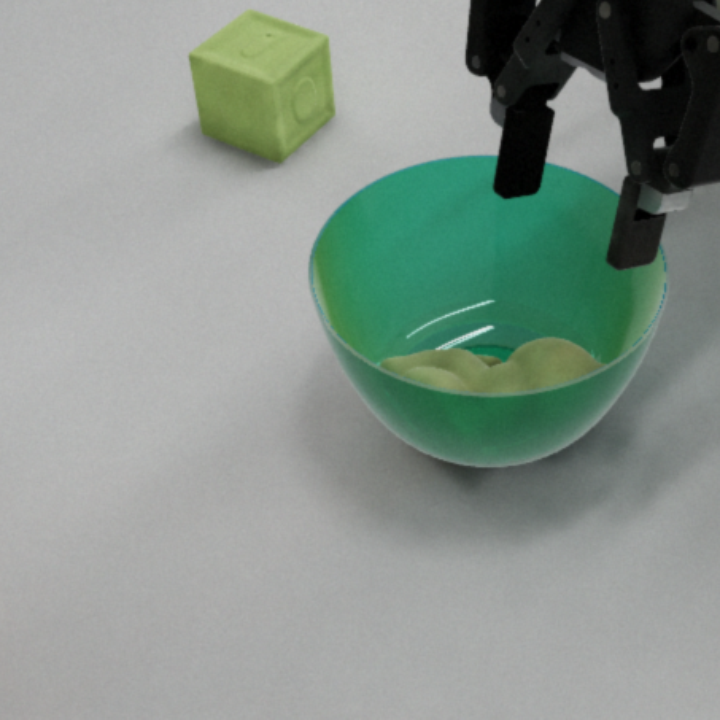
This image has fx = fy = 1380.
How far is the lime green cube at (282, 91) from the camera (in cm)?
78.3
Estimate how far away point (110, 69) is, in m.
0.82
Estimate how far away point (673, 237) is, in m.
0.72
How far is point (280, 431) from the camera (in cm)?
61.9
